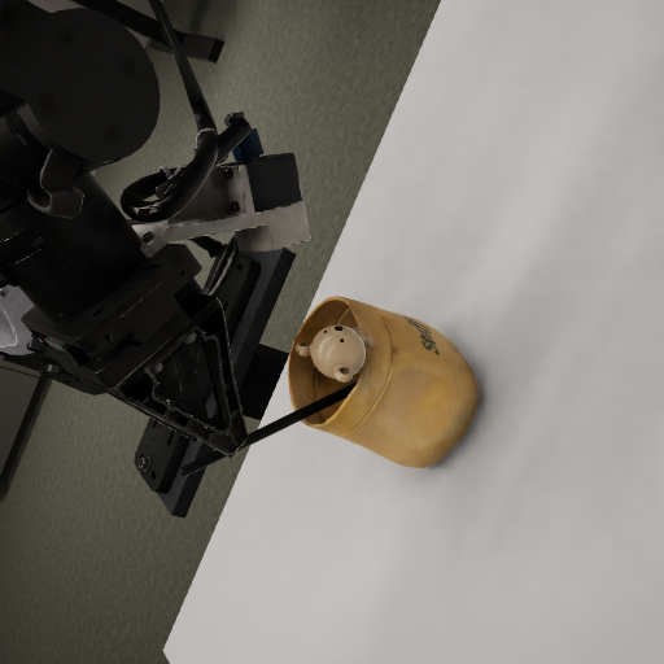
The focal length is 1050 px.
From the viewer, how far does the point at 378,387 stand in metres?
0.535

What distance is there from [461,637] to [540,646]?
0.181 feet

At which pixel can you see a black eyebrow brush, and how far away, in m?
(332, 397), 0.565 m

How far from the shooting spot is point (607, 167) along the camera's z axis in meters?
0.538

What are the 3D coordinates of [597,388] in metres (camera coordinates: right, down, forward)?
(0.126, 0.027, 0.499)

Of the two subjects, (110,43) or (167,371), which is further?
(167,371)

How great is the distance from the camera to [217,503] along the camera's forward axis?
239.7 centimetres

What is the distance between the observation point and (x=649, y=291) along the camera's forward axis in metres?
0.490

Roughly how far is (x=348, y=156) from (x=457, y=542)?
6.193ft

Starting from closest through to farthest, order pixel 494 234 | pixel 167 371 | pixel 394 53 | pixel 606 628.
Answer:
pixel 606 628
pixel 494 234
pixel 167 371
pixel 394 53

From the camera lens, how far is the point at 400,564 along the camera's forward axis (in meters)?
0.583

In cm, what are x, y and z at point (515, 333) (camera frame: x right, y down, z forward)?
(9.8, 0.1, 56.0)

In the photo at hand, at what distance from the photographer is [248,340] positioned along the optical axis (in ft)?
2.615

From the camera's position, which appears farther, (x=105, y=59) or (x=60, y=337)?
(x=60, y=337)

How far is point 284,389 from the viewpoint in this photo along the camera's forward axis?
2.464 ft

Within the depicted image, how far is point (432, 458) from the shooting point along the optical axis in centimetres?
57.0

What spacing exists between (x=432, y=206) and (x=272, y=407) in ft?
0.640

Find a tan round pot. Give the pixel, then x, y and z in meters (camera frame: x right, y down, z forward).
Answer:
(423, 411), at (0.048, 0.042, 0.548)

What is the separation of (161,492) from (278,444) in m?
0.142
